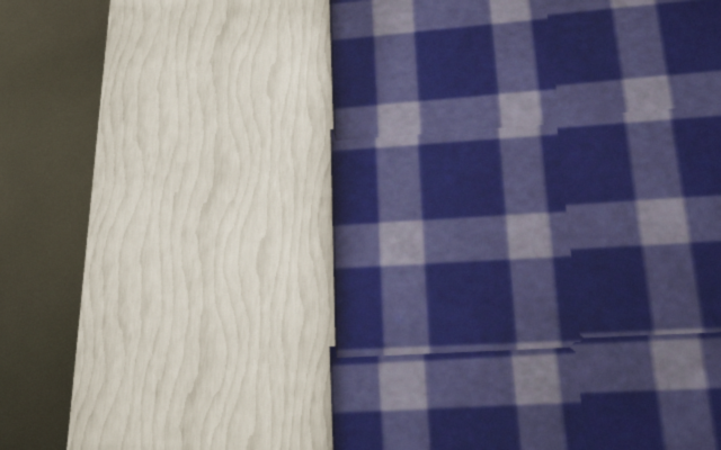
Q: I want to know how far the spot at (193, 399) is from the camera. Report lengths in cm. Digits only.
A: 21.5
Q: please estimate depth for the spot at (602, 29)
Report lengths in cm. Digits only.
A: 22.1
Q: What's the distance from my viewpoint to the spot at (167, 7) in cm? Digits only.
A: 25.0
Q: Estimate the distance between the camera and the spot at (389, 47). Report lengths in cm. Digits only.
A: 23.0
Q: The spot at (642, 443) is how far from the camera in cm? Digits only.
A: 19.1
